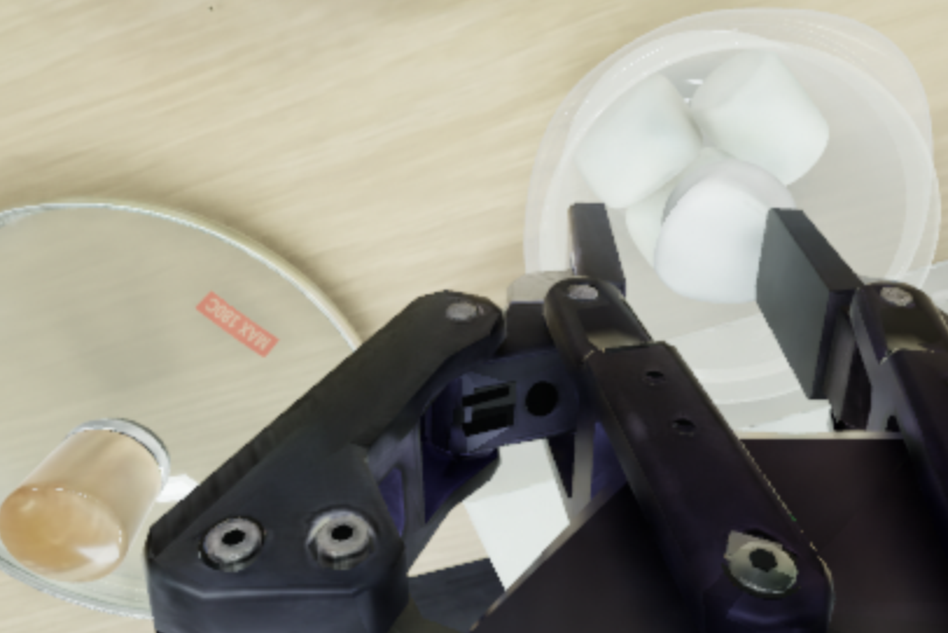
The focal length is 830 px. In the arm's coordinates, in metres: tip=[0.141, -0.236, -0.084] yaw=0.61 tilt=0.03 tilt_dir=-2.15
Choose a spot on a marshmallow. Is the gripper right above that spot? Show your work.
Marshmallow: pixel (788, 129)
Going straight down, the gripper lands at: (670, 217)
Offset right in the image: about 0.034 m
Offset up in the image: about 0.012 m
Image right, in the arm's axes = (cos(yaw), sin(yaw)) = (cos(0.61), sin(0.61)) = (0.820, 0.573)
Image up, in the arm's axes = (-sin(yaw), cos(yaw)) = (-0.573, 0.820)
Move = offset right * image right + offset up * image up = 0.034 * (0.820, 0.573) + 0.012 * (-0.573, 0.820) = (0.021, 0.029) m
Goal = tip + move = (0.141, -0.236) + (0.021, 0.029) = (0.162, -0.207) m
Length of the move = sqrt(0.021^2 + 0.029^2) = 0.036 m
Lined up (within 0.02 m)? 0.036 >= 0.02, so no
